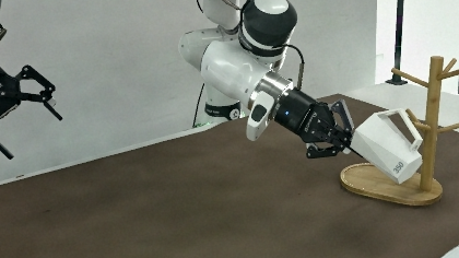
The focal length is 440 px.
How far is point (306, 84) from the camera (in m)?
2.307
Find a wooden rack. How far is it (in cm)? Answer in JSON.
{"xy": [424, 195], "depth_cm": 89.3}
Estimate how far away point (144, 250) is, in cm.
77.1
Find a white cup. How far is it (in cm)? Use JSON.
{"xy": [381, 139], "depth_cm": 74.0}
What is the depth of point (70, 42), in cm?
159.0
